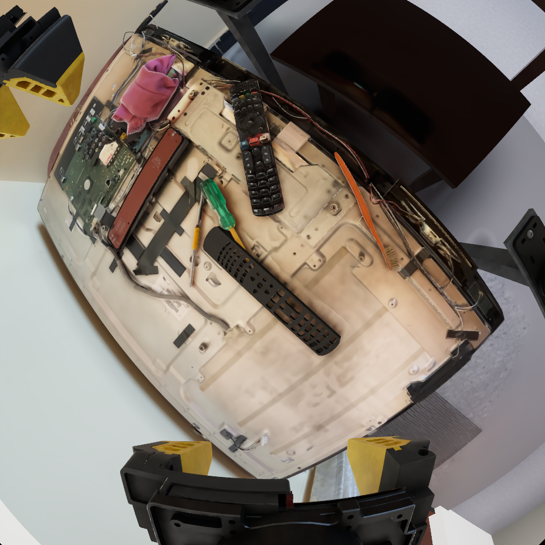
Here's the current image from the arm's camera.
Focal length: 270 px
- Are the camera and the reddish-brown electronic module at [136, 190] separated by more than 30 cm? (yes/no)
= yes
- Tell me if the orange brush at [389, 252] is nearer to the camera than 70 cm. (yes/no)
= yes
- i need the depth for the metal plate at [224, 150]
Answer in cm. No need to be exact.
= 38
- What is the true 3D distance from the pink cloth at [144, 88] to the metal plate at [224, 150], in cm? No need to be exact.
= 20
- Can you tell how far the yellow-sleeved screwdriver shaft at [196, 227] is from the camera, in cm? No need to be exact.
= 41
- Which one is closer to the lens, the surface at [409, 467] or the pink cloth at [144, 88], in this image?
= surface at [409, 467]
